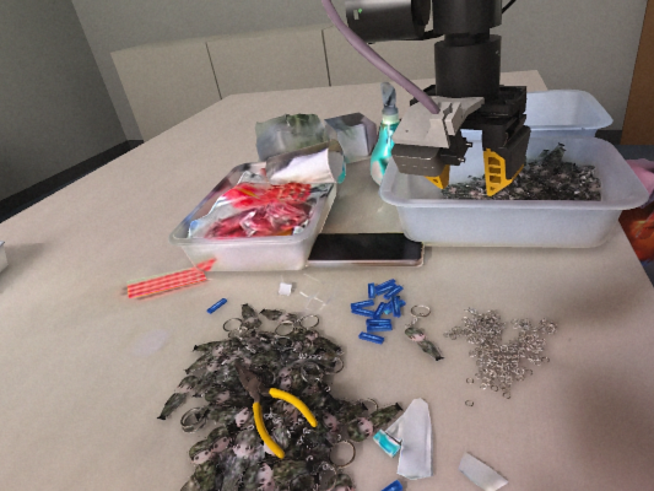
Which object has the greater depth, the surface at (70,457) or the surface at (324,287)? Reply in plain English.
Answer: It's the surface at (324,287).
What's the length of the vector from the surface at (199,435) to the surface at (470,14)? Reply in plain English.
Answer: The distance is about 44.4 cm.
How much distance separates the camera from the surface at (470,14)? Reply in plain English.
Answer: About 34.1 cm.
Ranking the surface at (199,435) and the surface at (419,300) by distance from the camera, which comes out farther? Reply in plain English.
Answer: The surface at (419,300) is farther.
Report the point-to-point distance between the surface at (593,368) and the surface at (70,457). Reply in plain English.
Answer: Just about 51.3 cm.
